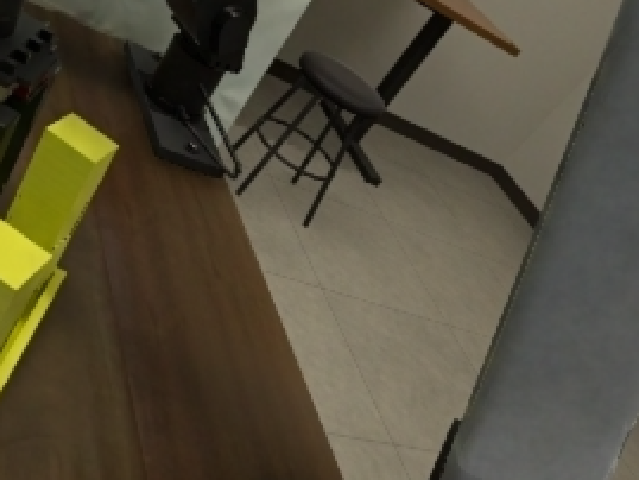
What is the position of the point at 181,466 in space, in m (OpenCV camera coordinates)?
(-0.083, 0.135, 0.401)

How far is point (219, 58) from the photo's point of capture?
68.9cm

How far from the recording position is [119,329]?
45.8 centimetres

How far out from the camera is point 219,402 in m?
0.47

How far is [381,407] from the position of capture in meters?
2.02

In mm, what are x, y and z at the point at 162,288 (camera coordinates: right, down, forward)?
(-121, 37, 522)

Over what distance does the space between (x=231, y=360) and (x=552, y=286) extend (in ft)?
0.95

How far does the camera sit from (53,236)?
36.1 cm

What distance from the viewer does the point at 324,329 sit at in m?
2.15

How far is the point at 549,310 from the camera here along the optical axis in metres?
0.27

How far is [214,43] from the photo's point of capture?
673 mm
